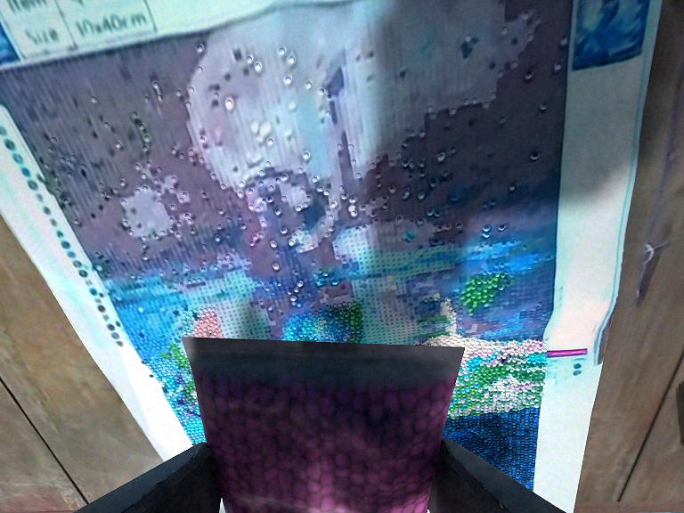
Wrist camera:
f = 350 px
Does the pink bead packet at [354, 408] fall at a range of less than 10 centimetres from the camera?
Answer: yes
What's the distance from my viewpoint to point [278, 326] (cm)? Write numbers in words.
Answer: nineteen centimetres
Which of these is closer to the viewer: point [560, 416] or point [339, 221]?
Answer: point [339, 221]
